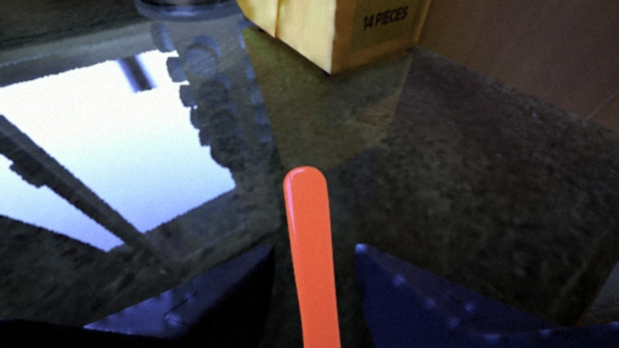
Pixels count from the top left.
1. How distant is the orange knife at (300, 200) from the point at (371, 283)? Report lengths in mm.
59 mm
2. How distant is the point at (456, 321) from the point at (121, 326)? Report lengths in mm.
48 mm
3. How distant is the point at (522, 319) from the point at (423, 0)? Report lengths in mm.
239 mm
